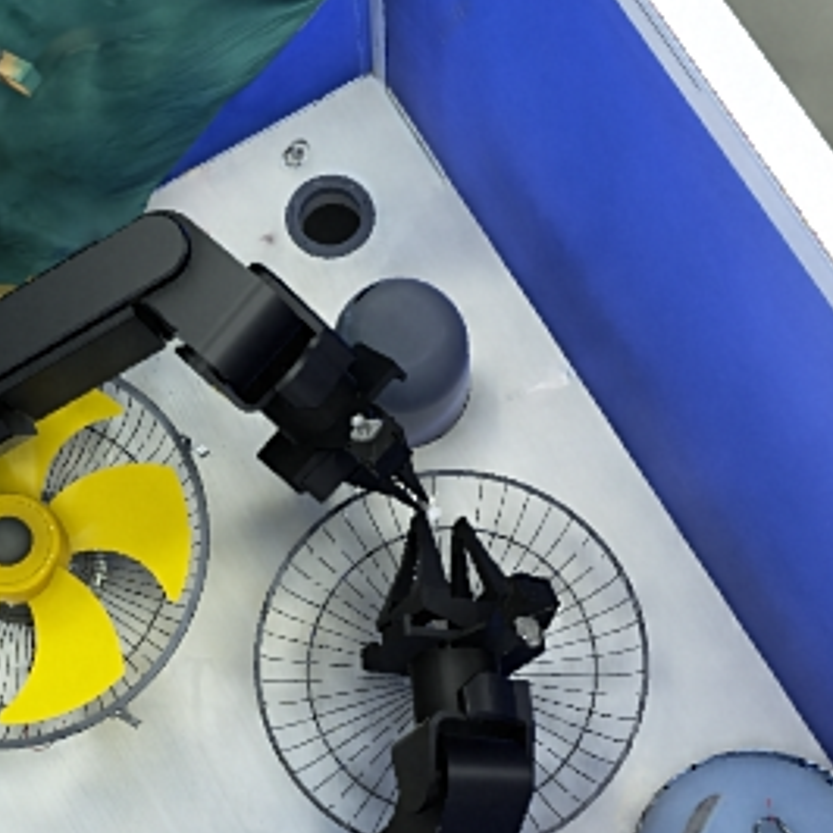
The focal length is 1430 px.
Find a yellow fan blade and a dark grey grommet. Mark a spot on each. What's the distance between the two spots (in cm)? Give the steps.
Yellow fan blade: at (111, 508), depth ≈ 104.8 cm
Dark grey grommet: at (352, 192), depth ≈ 121.9 cm
Gap across the image ≈ 33.0 cm
Depth gap = 121.9 - 104.8 = 17.1 cm
Straight-line distance = √(gap across the image² + depth gap²) = √(33.0² + 17.1²) = 37.2 cm
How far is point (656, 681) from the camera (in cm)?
113.0
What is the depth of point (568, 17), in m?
0.809
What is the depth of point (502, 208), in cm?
112.0
